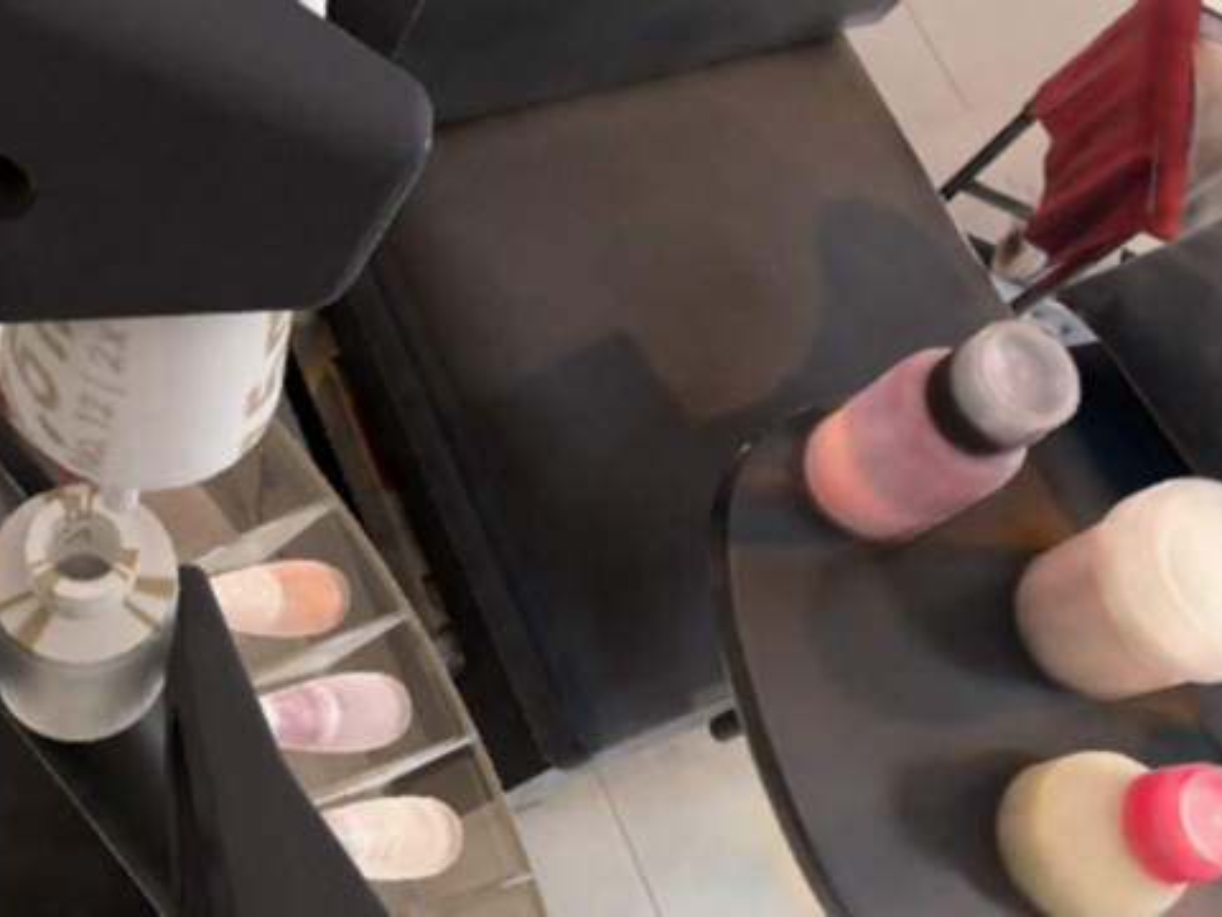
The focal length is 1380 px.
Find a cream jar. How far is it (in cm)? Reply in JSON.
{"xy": [1060, 638], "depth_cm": 57.6}
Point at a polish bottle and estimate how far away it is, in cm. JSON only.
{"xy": [304, 592], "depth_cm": 39.8}
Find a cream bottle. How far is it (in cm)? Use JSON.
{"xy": [1098, 874], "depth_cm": 51.7}
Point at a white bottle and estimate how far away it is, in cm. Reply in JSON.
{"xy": [87, 663], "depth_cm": 14.3}
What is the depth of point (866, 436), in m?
0.56
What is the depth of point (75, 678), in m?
0.15
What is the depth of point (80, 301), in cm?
6.4
